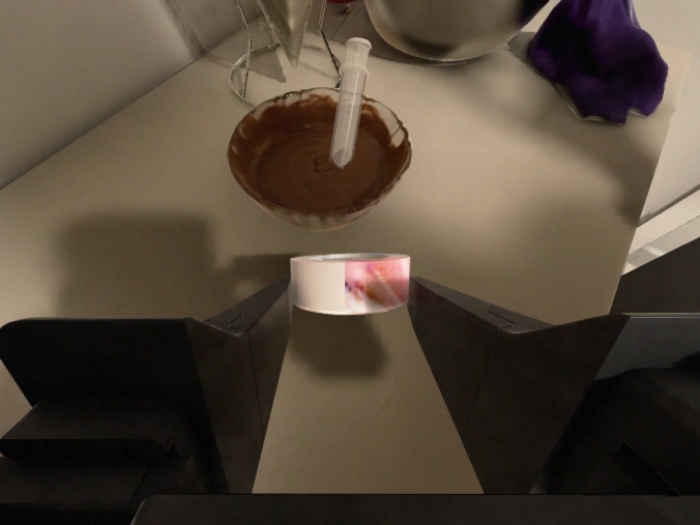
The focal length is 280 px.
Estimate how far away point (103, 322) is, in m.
0.039
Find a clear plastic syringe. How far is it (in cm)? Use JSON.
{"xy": [348, 114], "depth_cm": 19.5}
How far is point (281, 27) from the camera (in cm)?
24.3
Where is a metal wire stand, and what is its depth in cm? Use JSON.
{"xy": [253, 104], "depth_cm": 28.4}
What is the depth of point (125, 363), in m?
0.042
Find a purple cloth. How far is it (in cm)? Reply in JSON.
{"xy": [620, 75], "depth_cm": 25.6}
